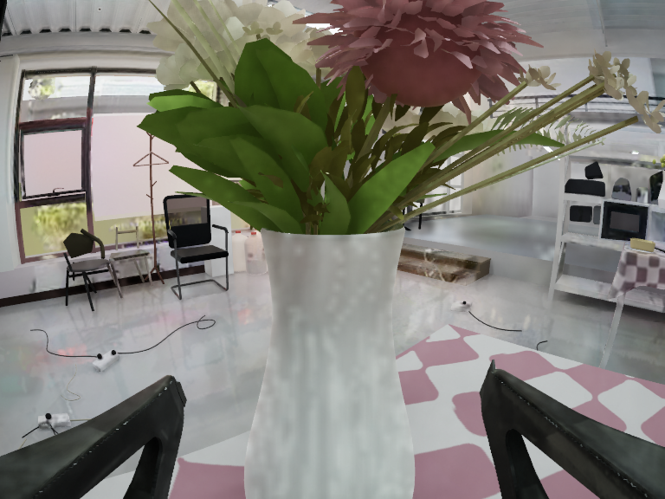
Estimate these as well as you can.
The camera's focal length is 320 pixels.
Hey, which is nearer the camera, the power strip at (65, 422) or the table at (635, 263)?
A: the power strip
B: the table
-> A
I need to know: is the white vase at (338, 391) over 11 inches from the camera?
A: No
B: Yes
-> A
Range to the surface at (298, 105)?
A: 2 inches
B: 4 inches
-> B
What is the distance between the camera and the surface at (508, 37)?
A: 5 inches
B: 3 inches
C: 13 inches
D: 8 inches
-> B
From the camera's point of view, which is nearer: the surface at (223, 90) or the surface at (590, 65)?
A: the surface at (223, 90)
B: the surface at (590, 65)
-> B
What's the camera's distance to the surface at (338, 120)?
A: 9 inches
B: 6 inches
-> B
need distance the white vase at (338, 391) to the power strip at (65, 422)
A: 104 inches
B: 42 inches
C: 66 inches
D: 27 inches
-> C
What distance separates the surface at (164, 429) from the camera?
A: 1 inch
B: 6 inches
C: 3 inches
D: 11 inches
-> C
